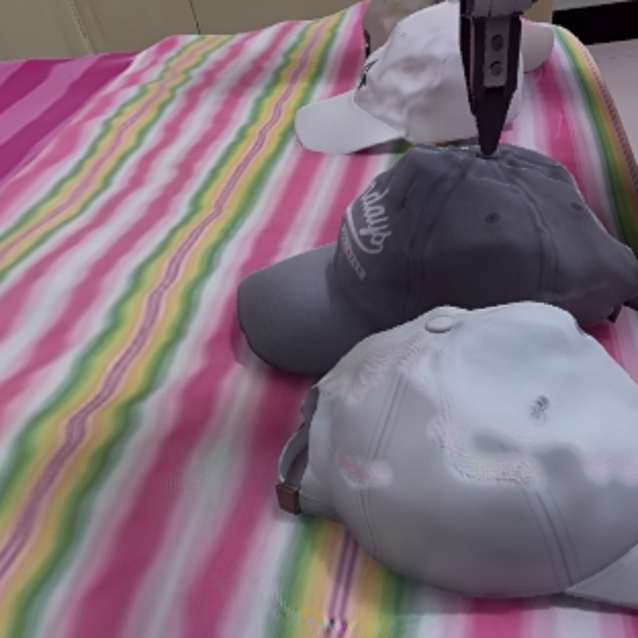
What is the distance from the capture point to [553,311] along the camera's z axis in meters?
0.281

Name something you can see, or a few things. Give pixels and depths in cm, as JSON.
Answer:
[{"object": "pale cap", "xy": [481, 401], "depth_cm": 24.2}]

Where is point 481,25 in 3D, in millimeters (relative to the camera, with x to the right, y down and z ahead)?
(72, -122, 275)

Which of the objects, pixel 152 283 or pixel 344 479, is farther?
pixel 152 283

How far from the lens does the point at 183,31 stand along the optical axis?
1995mm

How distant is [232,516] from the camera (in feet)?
1.073

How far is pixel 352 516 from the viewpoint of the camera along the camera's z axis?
0.281 m

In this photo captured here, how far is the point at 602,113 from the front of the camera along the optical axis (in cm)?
73.7

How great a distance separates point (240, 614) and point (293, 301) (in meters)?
0.230

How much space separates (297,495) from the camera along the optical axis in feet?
1.022

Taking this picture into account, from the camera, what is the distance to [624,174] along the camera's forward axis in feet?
2.033

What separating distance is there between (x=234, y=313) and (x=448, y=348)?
0.260m

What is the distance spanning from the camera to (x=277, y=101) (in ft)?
2.806

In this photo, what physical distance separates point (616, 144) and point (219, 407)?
55.3 cm

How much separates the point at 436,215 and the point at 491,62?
0.103 meters

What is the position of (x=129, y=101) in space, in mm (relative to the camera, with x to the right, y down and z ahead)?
(-286, -317, 993)

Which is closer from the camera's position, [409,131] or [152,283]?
[152,283]
